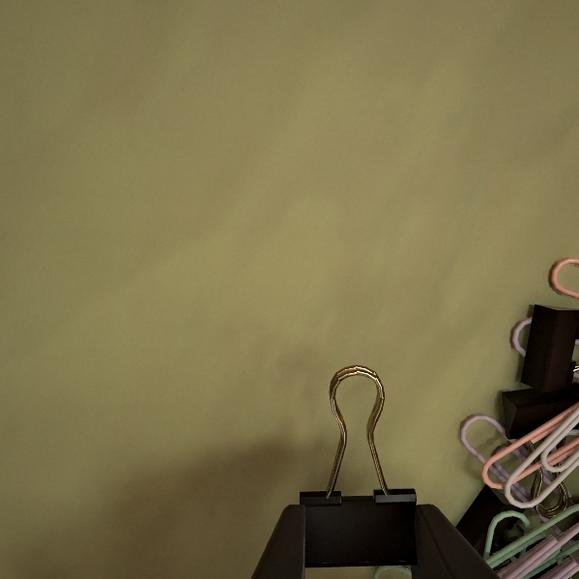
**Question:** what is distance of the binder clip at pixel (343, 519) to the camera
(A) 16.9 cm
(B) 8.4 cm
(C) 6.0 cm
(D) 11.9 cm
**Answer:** (B)

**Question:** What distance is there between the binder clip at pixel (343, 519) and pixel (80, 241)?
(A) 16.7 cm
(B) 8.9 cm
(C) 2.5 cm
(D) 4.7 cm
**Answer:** (B)

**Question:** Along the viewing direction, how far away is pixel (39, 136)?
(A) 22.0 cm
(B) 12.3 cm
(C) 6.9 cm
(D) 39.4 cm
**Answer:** (B)

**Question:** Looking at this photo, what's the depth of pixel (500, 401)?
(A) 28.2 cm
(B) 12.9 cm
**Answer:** (B)

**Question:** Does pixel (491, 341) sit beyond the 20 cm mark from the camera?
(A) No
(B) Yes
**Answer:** (A)

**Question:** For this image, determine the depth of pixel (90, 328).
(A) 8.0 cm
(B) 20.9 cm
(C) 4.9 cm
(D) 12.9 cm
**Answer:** (D)

